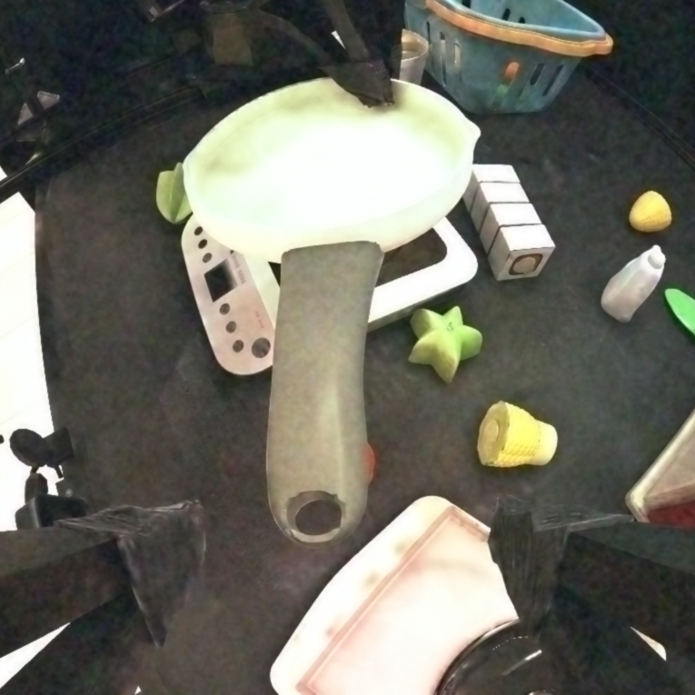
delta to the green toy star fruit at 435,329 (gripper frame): 5.0 cm to the right, 1.0 cm up and 17.6 cm forward.
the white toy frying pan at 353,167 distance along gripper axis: 12.5 cm.
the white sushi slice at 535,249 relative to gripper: 12.8 cm to the right, 6.3 cm up and 20.6 cm forward.
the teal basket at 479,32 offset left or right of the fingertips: 10.8 cm to the right.
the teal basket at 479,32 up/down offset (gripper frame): 25.8 cm up.
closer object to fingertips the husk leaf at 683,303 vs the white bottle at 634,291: The white bottle.
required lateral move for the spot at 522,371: Right.
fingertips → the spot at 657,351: 31.2 cm.
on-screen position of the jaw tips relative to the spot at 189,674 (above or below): Above.
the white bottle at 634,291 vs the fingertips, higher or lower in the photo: Higher.
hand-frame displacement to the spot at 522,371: 11.5 cm to the right, 2.0 cm down and 18.9 cm forward.
